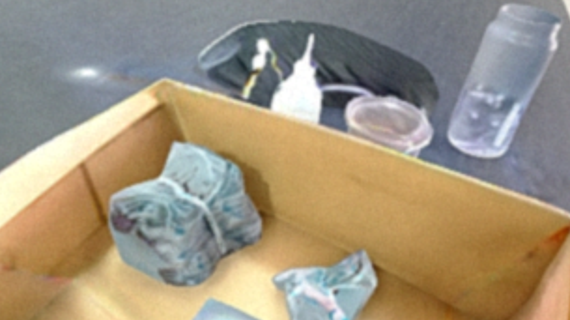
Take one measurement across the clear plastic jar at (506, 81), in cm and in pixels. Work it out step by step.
Physical size ≈ 7.2 cm
Endpoints: (473, 65), (532, 94)
Apparent size = √((532 − 473)² + (94 − 65)²) = 66 px
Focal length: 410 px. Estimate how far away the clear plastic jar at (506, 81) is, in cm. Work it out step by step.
Distance = focal length × physical size ÷ apparent size = 410 × 7.2 ÷ 66 = 44.7 cm
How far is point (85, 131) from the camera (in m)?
0.278
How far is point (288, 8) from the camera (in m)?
0.879
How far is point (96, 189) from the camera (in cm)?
30.0
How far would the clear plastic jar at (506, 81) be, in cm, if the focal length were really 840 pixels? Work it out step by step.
Distance = focal length × physical size ÷ apparent size = 840 × 7.2 ÷ 66 = 91.6 cm
